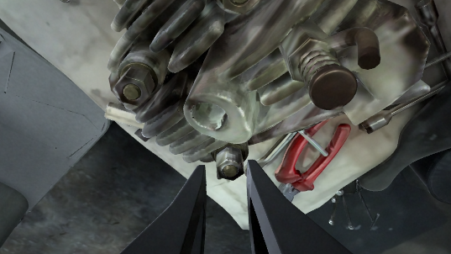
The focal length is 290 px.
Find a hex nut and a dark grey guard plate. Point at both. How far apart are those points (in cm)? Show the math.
Hex nut: at (231, 156), depth ~ 11.7 cm
Dark grey guard plate: at (435, 121), depth ~ 33.8 cm
Gap in the image plane ~ 24.9 cm
Depth gap = 33.8 - 11.7 = 22.1 cm
Distance = sqrt(gap in the image plane**2 + depth gap**2) = sqrt(24.9**2 + 22.1**2) = 33.3 cm
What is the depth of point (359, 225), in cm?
98.1
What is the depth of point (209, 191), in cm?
44.5
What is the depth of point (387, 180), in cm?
42.3
